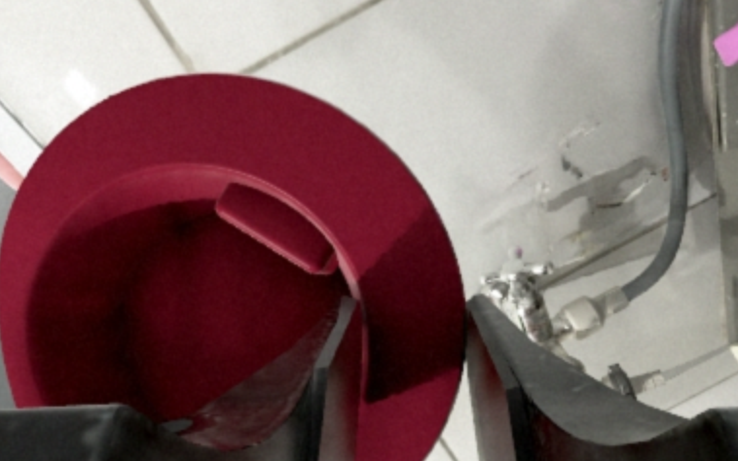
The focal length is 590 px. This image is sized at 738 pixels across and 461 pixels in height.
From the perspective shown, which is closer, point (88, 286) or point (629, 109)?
point (88, 286)

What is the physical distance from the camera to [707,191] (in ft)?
1.815

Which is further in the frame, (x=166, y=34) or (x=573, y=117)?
(x=573, y=117)

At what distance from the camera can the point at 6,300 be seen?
0.147 meters

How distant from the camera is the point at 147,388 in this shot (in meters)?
0.179

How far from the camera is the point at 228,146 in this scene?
137 millimetres

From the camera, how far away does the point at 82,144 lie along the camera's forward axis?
0.141m

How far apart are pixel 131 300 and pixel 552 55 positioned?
1.216 ft

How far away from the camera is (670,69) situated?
451 millimetres

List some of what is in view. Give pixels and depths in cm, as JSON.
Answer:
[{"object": "hose", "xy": [672, 86], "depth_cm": 46.0}]

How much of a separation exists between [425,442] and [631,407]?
7.3cm

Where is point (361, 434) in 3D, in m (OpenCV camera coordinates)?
(-0.002, 0.049, 0.138)

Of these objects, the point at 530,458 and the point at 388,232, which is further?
the point at 388,232

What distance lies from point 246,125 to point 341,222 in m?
0.031

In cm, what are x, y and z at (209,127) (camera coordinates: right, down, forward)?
(-3.6, -2.3, 13.8)

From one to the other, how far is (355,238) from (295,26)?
29.4cm

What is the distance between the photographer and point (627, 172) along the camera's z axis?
0.518 metres

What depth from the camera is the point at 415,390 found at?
136 millimetres
